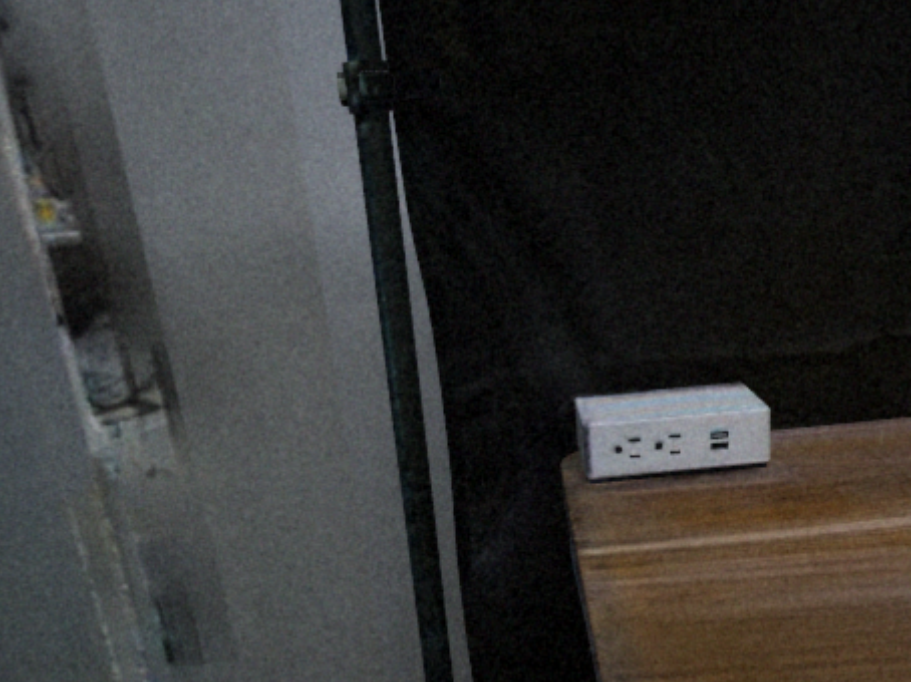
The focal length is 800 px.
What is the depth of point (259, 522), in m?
1.403
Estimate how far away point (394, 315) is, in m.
0.515
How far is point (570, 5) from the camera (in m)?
0.514
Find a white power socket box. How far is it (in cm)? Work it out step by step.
Location: (715, 444)
Edge pixels: (578, 441), (770, 423)
Apparent span = √((770 − 578)² + (441 − 423)²) = 193 px
True span ≈ 14.3 cm
Depth = focal length × true span / apparent span = 800 × 14.3 / 193 = 59.3 cm
